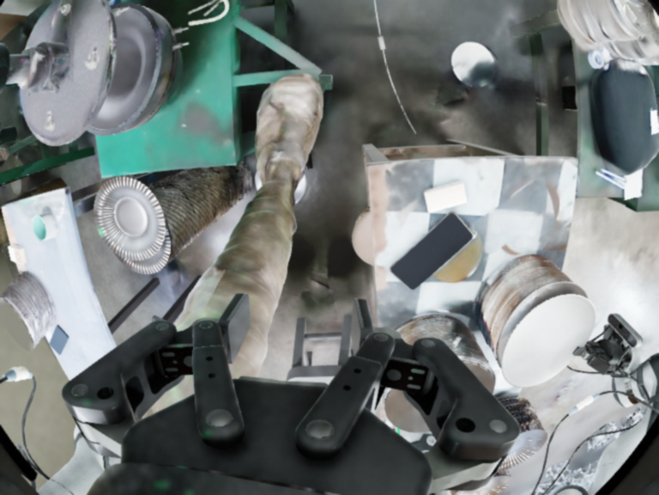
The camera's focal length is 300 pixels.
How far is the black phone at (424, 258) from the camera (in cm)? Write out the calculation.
True size ≈ 16.9 cm
Edge pixels: (399, 281), (464, 222)
Size in the image = √((464 - 399)² + (281 - 222)²) = 88 px
Depth = focal length · true size / size in the image = 300 · 16.9 / 88 = 57.6 cm
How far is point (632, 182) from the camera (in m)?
0.482
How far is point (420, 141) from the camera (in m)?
1.195
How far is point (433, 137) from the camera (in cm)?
118.2
